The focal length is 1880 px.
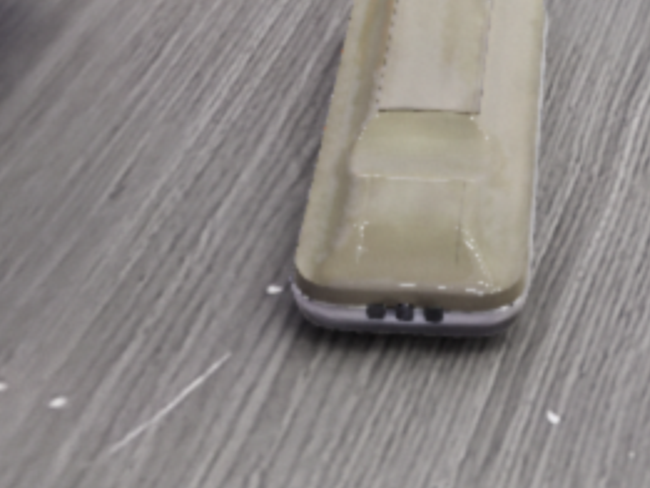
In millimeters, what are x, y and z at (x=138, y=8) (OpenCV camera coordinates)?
(-51, -64, 518)

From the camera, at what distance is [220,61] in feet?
1.626

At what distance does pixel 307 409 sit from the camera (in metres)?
0.388

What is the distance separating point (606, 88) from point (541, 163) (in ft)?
0.124

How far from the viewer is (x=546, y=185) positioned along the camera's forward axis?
17.58 inches

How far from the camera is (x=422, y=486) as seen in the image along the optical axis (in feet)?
1.210

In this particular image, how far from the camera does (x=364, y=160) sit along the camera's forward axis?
0.423 meters

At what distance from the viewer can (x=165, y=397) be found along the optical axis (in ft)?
1.289

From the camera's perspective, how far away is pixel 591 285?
1.365ft

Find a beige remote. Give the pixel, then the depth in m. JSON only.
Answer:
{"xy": [407, 187], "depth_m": 0.409}

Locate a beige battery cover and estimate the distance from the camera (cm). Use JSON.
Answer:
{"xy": [429, 26], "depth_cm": 45.9}

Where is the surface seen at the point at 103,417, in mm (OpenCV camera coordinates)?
(-45, 35, 389)

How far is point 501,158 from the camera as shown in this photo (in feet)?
1.395
